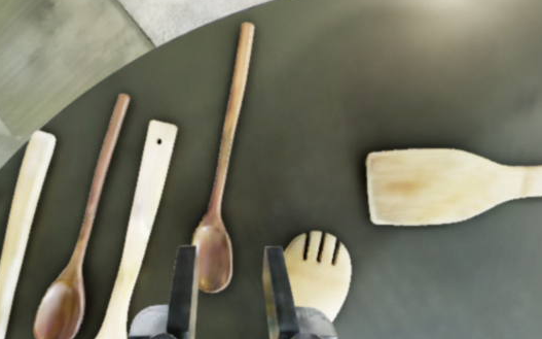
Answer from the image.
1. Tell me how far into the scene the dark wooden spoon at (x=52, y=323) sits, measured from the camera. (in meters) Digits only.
0.248
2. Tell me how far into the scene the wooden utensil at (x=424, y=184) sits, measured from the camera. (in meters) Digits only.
0.264
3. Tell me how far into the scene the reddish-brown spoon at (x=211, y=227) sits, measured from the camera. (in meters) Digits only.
0.256
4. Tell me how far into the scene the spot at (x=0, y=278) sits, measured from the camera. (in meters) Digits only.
0.241
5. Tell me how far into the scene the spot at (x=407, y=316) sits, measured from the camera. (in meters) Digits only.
0.277
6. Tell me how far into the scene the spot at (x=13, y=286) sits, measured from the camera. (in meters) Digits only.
0.246
